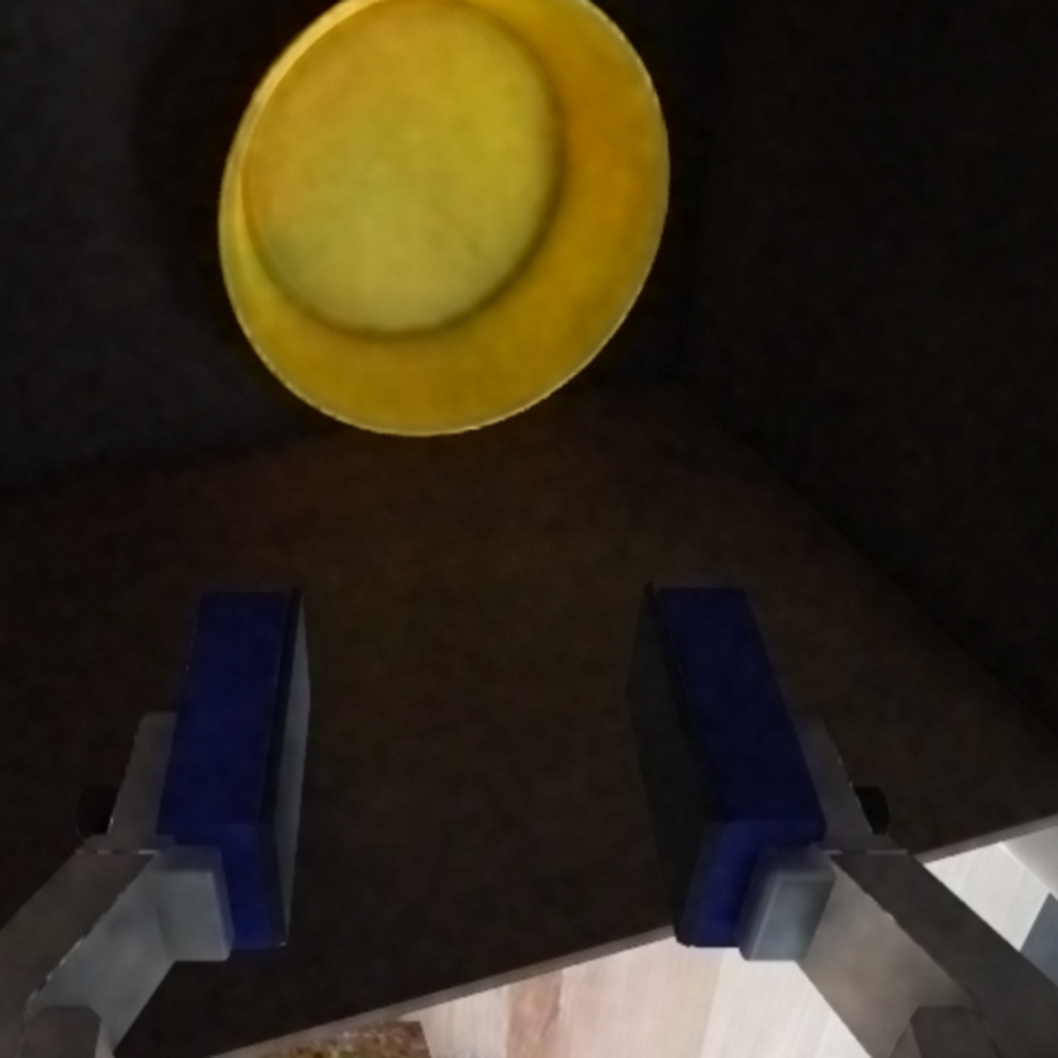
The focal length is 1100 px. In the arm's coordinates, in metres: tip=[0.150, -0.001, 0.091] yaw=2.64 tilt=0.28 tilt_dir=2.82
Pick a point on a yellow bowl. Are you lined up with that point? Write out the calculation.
Yellow bowl: pixel (473, 233)
Where the gripper would land: (238, 192)
Offset right in the picture ≈ 0.069 m
Offset up in the picture ≈ -0.022 m
Picture right, in the arm's axes = (cos(yaw), sin(yaw)) = (cos(2.64), sin(2.64)) = (-0.877, 0.481)
Picture up, in the arm's axes = (-sin(yaw), cos(yaw)) = (-0.481, -0.877)
Move = offset right * picture right + offset up * picture up = 0.069 * (-0.877, 0.481) + (-0.022) * (-0.481, -0.877) = (-0.050, 0.052) m
New position = tip + move = (0.150, -0.001) + (-0.050, 0.052) = (0.100, 0.051) m
Distance to move = sqrt((-0.050)^2 + 0.052^2) = 0.072 m
Lined up (within 0.02 m)? 0.072 >= 0.02, so no
